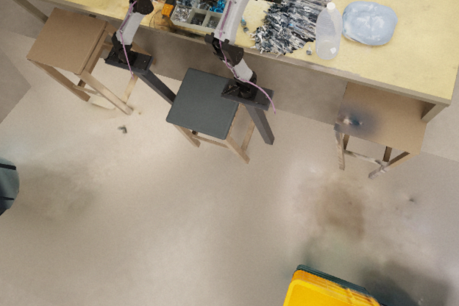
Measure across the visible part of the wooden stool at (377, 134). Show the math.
Physical span ≈ 42.9 cm
Opposite edges: (334, 123), (421, 146)
Apparent span = √((421 - 334)² + (146 - 123)²) = 90 px
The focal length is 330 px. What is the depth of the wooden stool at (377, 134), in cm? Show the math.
Depth = focal length · physical span / apparent span = 330 · 42.9 / 90 = 157.3 cm
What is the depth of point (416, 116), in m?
1.638
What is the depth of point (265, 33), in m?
1.516
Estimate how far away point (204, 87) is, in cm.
182.6
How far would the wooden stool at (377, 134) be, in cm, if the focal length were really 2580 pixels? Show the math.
Depth = focal length · physical span / apparent span = 2580 · 42.9 / 90 = 1229.8 cm
